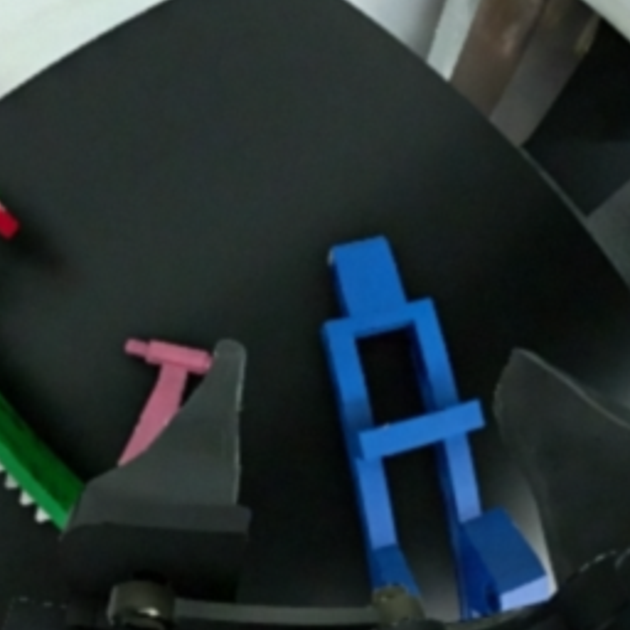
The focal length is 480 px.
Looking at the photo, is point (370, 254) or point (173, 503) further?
point (370, 254)

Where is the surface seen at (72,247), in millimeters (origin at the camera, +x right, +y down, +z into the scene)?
(-139, -39, 247)

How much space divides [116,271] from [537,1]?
54.0 cm

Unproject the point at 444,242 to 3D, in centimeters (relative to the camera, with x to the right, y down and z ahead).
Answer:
(7.5, -4.0, 26.6)

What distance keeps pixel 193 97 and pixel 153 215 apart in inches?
3.52

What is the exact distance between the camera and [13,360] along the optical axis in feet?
0.747

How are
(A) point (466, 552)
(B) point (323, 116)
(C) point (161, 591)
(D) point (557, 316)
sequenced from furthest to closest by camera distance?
1. (B) point (323, 116)
2. (D) point (557, 316)
3. (A) point (466, 552)
4. (C) point (161, 591)

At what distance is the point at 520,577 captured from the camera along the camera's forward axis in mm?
173

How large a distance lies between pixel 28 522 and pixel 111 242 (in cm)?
16.7

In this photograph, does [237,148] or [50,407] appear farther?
[237,148]

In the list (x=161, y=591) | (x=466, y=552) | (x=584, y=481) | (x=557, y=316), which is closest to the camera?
(x=161, y=591)

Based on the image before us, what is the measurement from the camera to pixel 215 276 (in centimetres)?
25.0

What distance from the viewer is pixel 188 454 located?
67 millimetres

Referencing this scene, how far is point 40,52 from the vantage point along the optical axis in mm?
269

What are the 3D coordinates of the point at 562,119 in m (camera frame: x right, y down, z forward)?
(0.584, -0.421, 0.933)

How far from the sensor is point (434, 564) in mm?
222

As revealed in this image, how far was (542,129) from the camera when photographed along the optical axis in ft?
3.290

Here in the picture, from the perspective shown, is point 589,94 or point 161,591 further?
point 589,94

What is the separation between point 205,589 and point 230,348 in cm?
6.4

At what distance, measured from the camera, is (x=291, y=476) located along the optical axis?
22.8cm

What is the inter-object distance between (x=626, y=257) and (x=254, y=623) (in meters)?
1.302

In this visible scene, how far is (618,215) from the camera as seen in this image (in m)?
1.081

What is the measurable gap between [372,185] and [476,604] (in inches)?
9.05
